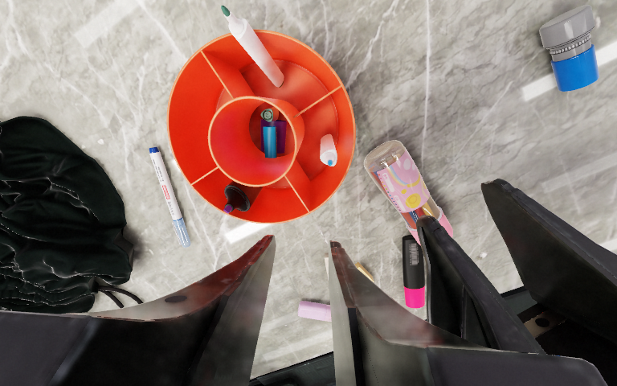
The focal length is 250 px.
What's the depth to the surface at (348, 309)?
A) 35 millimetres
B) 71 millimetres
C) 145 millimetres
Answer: B
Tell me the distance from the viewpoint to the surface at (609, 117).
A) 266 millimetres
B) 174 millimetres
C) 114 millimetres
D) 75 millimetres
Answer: A
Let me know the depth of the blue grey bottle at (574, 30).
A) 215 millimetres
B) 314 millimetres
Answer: A
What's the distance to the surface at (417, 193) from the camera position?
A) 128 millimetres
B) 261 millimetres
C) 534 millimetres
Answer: B
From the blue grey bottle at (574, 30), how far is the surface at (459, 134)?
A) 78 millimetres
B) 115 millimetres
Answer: B
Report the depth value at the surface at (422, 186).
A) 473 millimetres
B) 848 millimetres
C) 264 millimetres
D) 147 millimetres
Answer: C
